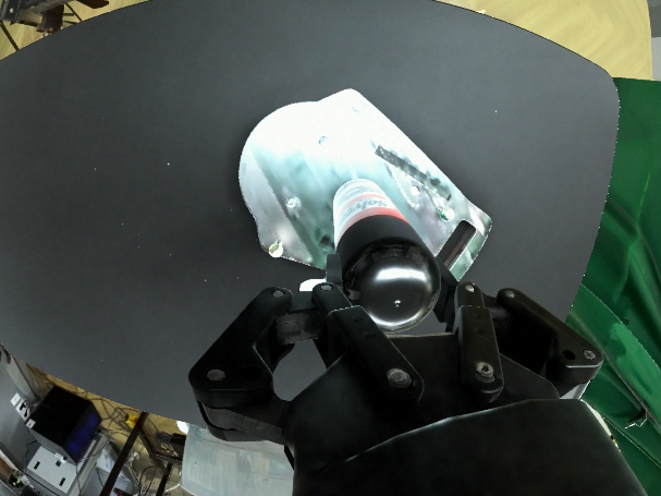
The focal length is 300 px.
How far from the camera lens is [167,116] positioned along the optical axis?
28.6 cm

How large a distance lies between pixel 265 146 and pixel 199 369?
0.25 metres

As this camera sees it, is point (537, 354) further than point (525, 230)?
No

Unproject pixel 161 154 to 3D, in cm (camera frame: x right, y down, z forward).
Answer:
(-19.5, -10.7, 30.2)

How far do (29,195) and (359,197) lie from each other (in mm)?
514

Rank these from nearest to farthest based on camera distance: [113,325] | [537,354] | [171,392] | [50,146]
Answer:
[537,354] → [50,146] → [113,325] → [171,392]

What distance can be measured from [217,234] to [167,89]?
0.18 metres

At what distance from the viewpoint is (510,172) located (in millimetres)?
310

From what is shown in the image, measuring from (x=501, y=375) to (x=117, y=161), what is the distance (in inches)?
16.30

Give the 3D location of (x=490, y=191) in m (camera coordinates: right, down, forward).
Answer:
(0.187, -0.066, 0.319)

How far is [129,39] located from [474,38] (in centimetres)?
40.0

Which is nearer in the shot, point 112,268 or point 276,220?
point 276,220

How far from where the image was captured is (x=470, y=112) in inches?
11.27

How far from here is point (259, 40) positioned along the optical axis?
0.852 feet

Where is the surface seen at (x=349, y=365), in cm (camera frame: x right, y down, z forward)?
(0.5, 3.4, 8.4)

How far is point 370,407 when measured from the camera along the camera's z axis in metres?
0.07

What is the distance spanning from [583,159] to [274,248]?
411 mm

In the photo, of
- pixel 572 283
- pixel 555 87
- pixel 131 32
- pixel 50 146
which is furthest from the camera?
pixel 572 283

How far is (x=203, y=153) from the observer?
304 mm

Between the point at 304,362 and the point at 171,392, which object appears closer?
the point at 304,362

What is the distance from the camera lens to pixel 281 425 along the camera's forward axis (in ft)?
0.23

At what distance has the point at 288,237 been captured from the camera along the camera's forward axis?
12.51 inches

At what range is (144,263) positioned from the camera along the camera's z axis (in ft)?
1.16
